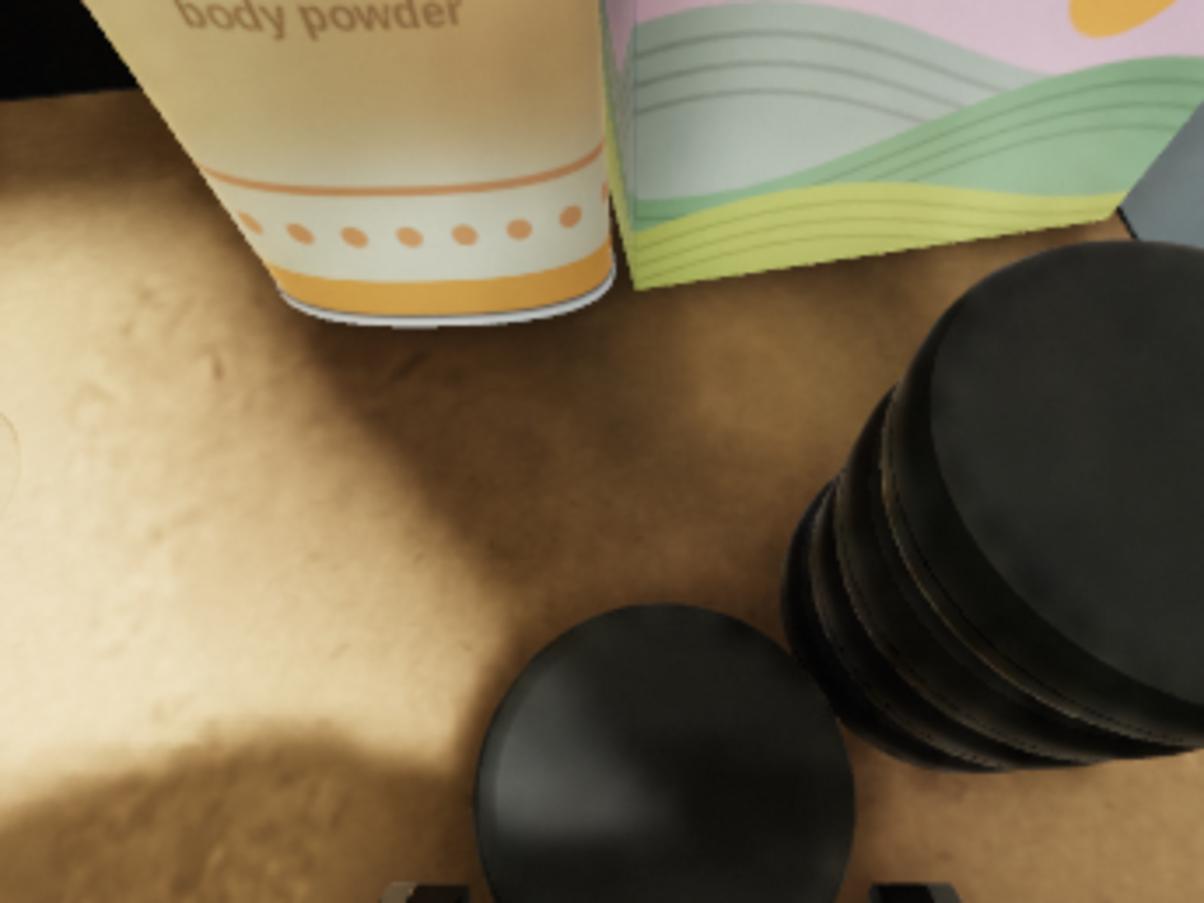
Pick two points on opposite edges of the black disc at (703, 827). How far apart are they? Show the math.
Real size ≈ 7.5 cm
Opposite edges: (490, 721), (839, 895)
Size in the image = √((839 − 490)² + (895 − 721)²) = 390 px
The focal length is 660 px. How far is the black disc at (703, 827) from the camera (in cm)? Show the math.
Depth = focal length × real size ÷ size in the image = 660 × 7.5 ÷ 390 = 12.7 cm
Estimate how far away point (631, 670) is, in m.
0.138
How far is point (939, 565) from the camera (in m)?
0.091
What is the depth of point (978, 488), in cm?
8.6
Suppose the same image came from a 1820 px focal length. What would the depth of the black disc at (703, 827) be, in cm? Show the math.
Depth = focal length × real size ÷ size in the image = 1820 × 7.5 ÷ 390 = 35.0 cm
